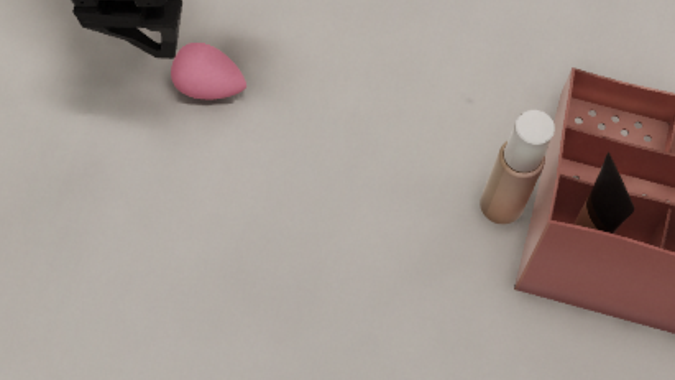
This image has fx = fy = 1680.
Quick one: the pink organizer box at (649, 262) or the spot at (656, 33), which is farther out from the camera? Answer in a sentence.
My answer is the spot at (656, 33).
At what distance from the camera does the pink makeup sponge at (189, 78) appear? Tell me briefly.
1184 millimeters or so.
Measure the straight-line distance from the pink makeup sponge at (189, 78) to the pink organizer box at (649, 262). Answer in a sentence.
I'd say 339 millimeters.
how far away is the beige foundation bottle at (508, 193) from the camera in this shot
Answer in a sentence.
It's roughly 1146 millimeters from the lens.
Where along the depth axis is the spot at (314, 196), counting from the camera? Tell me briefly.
Close to 1189 millimeters.
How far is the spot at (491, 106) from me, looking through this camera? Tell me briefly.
Around 1233 millimeters.
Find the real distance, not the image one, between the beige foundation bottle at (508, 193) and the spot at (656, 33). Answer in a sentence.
They're about 208 millimeters apart.
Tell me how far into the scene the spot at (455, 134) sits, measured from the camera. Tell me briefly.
Roughly 1220 millimeters.
